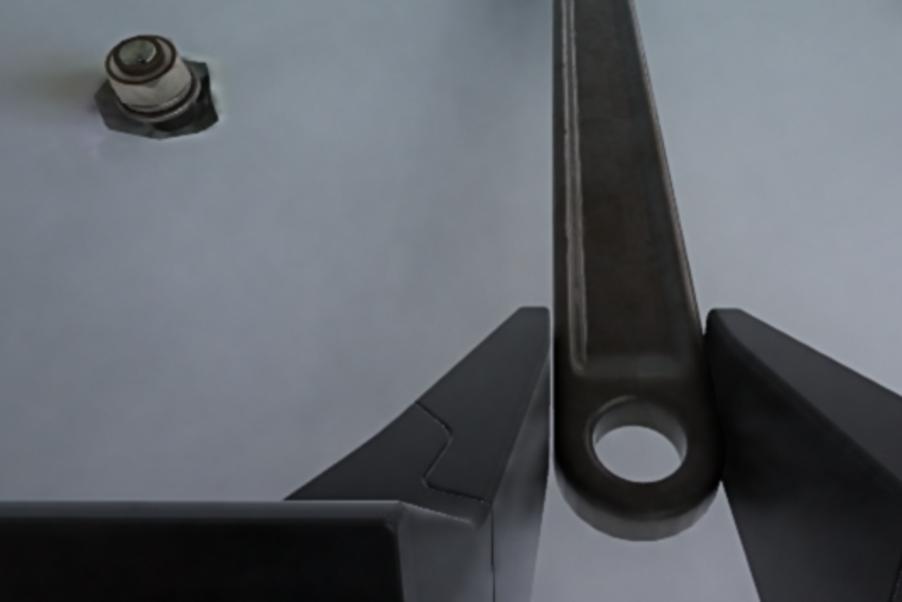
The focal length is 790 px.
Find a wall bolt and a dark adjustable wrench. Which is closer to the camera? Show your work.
Wall bolt: at (169, 120), depth: about 19.0 cm
Dark adjustable wrench: at (624, 335), depth: about 10.8 cm
Depths: 10.8 < 19.0
Closer to the camera: dark adjustable wrench
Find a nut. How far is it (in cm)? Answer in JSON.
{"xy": [169, 85], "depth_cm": 18.1}
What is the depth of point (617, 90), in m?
0.145
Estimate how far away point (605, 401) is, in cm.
9.9
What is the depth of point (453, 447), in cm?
6.5
